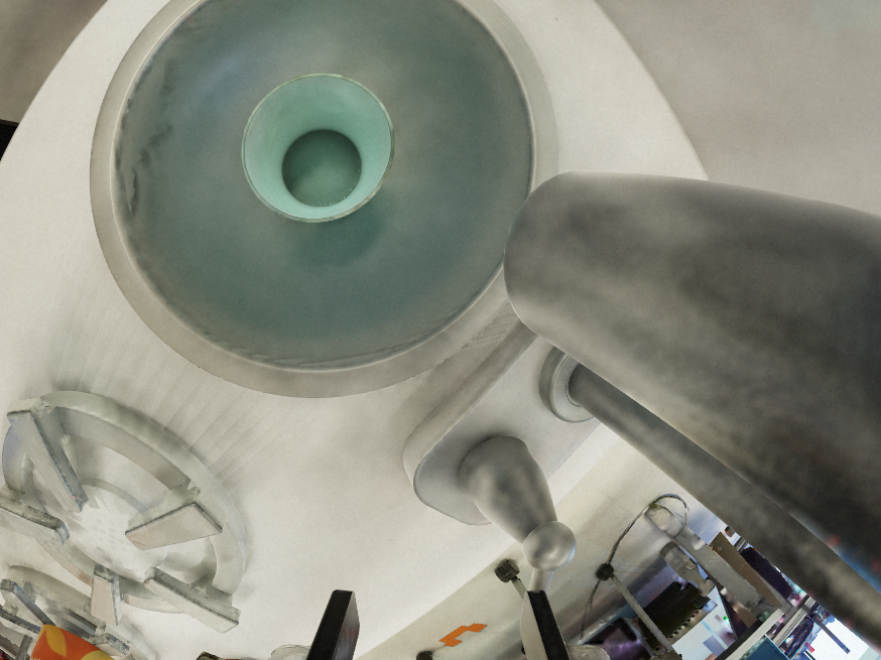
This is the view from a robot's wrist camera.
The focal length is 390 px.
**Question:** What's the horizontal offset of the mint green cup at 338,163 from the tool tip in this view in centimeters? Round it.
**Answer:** left: 5

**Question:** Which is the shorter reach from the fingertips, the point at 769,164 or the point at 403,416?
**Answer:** point at 403,416

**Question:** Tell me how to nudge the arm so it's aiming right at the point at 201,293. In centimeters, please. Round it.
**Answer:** left: 9, then up: 11

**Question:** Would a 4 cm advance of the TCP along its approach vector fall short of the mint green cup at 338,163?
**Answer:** yes

